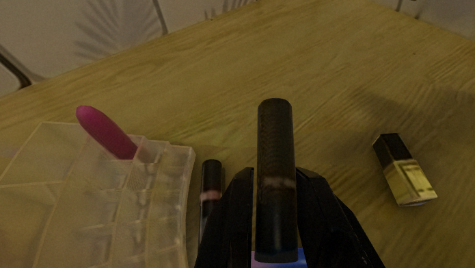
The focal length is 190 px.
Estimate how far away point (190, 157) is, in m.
0.184
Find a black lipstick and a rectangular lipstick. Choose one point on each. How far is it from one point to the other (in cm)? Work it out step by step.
Black lipstick: pixel (283, 222), depth ~ 8.5 cm
Rectangular lipstick: pixel (396, 145), depth ~ 18.6 cm
Difference in the image plane ~ 12.7 cm
Depth difference = 18.6 - 8.5 = 10.1 cm
Straight-line distance = sqrt(difference in the image plane**2 + depth difference**2) = sqrt(12.7**2 + 10.1**2) = 16.2 cm
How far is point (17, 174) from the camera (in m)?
0.146
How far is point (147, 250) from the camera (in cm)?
13.6
